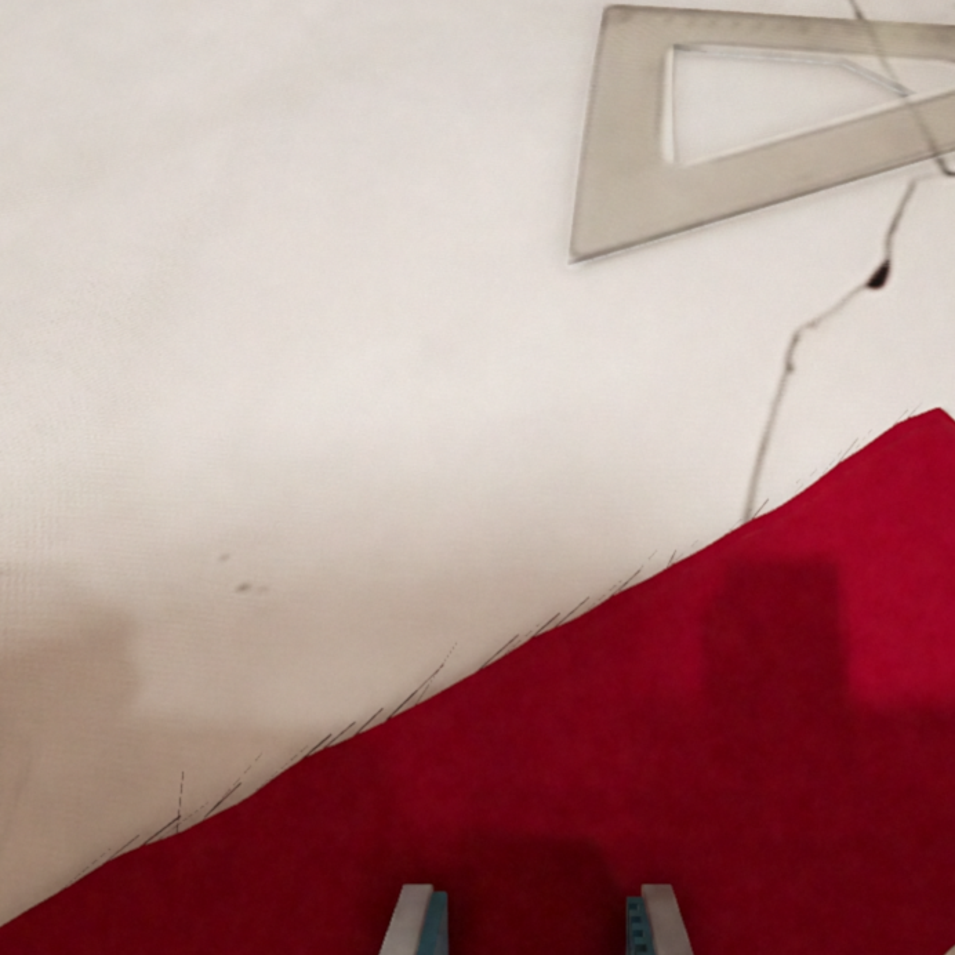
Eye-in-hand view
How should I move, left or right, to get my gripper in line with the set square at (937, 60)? Right, judging by the image.
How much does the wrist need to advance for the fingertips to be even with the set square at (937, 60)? Close to 20.3cm.
